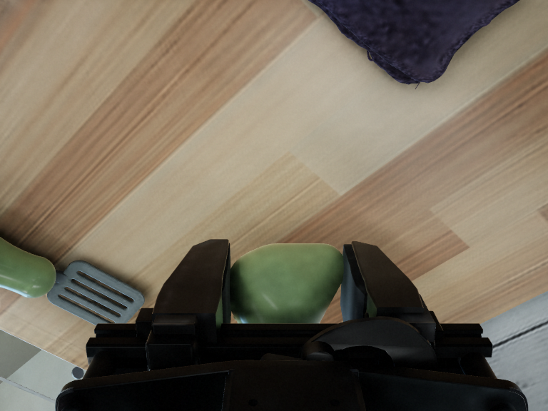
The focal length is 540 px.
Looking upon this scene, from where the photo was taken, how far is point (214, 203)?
8.53 inches

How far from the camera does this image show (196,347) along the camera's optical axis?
12.9 cm

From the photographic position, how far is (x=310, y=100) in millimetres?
187

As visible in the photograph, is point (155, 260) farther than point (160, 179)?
Yes

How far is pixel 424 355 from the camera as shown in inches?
4.83

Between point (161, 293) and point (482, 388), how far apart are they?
7.9 cm

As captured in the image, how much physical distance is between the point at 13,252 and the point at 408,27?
0.576 ft

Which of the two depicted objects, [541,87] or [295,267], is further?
[541,87]

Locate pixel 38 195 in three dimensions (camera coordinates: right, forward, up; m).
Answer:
(-0.093, 0.215, 0.004)

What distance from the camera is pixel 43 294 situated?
0.23 m

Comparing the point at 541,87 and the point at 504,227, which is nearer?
the point at 541,87

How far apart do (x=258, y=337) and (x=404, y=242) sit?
0.370 feet

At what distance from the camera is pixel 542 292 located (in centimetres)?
24.8

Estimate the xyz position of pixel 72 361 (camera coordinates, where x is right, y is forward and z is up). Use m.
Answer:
(-0.107, 0.288, -0.083)

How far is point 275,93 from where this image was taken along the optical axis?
0.607 ft

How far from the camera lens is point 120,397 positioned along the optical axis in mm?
115

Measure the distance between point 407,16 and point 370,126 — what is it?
0.05 meters
